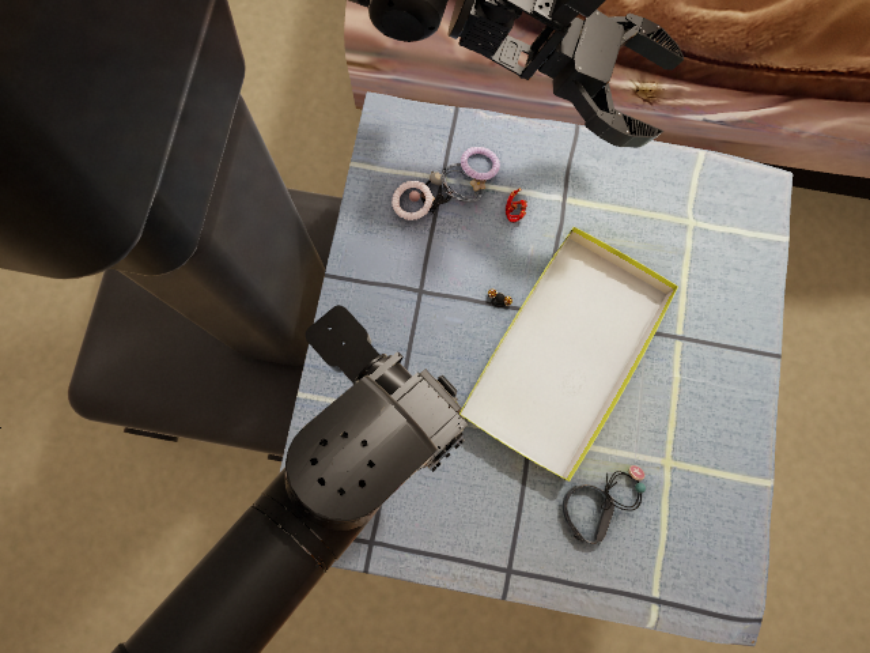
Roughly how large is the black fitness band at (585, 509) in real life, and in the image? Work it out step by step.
Physical size: about 6.8 cm
Edges: (576, 539), (594, 485)
Size in pixels = sqrt((594 - 576)^2 + (539 - 485)^2) = 57 px
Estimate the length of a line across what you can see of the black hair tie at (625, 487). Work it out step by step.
Physical size: about 5.1 cm
Edges: (604, 486), (645, 489)
Size in pixels = sqrt((645 - 604)^2 + (489 - 486)^2) = 41 px
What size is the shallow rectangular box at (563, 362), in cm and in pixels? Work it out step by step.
Physical size: about 29.3 cm
Edges: (513, 450), (626, 255)
Size in pixels = sqrt((626 - 513)^2 + (450 - 255)^2) = 225 px
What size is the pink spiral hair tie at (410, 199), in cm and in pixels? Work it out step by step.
Physical size: about 5.3 cm
Edges: (392, 206), (430, 193)
Size in pixels = sqrt((430 - 392)^2 + (206 - 193)^2) = 40 px
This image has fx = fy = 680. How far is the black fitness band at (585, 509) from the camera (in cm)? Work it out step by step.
Distance from the camera = focal length * physical size / size in pixels = 680 * 6.8 / 57 = 81.1 cm
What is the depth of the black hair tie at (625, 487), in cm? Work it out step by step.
Distance from the camera = focal length * physical size / size in pixels = 680 * 5.1 / 41 = 84.6 cm
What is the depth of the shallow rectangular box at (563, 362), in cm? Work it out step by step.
Distance from the camera = focal length * physical size / size in pixels = 680 * 29.3 / 225 = 88.6 cm
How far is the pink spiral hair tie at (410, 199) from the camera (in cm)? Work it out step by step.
Distance from the camera = focal length * physical size / size in pixels = 680 * 5.3 / 40 = 90.1 cm
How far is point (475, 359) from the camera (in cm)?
87.1
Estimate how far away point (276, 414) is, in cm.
112.2
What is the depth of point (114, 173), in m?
0.346
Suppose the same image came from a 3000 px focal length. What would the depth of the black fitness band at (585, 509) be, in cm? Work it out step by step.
Distance from the camera = focal length * physical size / size in pixels = 3000 * 6.8 / 57 = 357.9 cm
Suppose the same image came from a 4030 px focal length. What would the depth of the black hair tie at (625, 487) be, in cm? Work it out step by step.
Distance from the camera = focal length * physical size / size in pixels = 4030 * 5.1 / 41 = 501.3 cm
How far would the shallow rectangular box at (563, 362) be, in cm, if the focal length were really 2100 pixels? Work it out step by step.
Distance from the camera = focal length * physical size / size in pixels = 2100 * 29.3 / 225 = 273.5 cm
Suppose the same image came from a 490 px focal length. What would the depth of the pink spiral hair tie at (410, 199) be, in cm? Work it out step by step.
Distance from the camera = focal length * physical size / size in pixels = 490 * 5.3 / 40 = 64.9 cm
